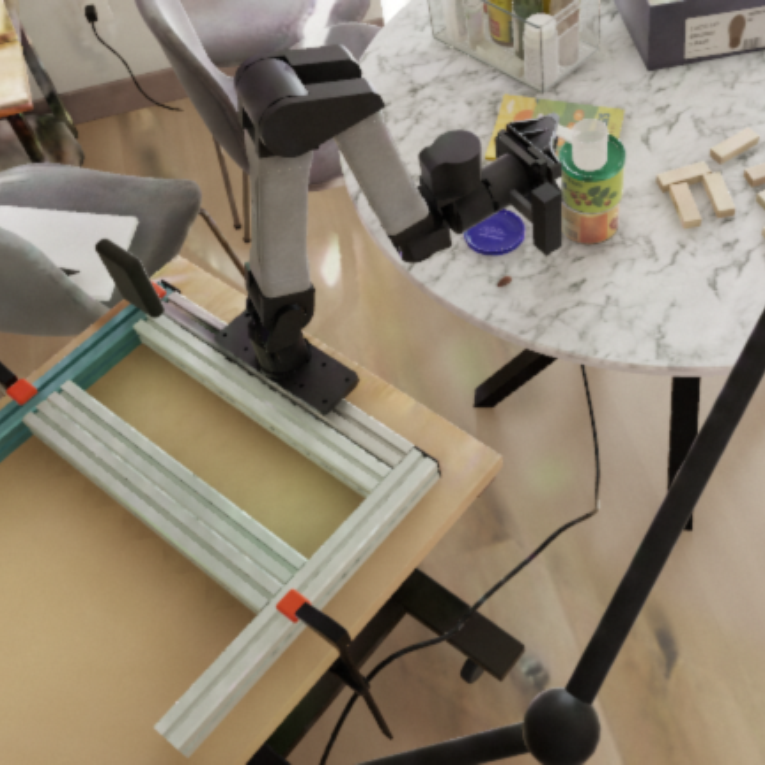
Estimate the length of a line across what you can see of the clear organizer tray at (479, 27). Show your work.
Real span ≈ 24.6 cm
Opposite edges: (449, 46), (598, 46)
Span in pixels = 598 - 449 = 149 px
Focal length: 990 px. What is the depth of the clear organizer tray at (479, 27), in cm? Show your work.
Distance from the camera = focal length * real span / span in pixels = 990 * 24.6 / 149 = 163.4 cm
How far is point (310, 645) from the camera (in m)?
1.08
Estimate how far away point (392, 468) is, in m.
1.18
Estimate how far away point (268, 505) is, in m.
1.19
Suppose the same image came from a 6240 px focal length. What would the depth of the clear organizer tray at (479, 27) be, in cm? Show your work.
Distance from the camera = focal length * real span / span in pixels = 6240 * 24.6 / 149 = 1030.2 cm
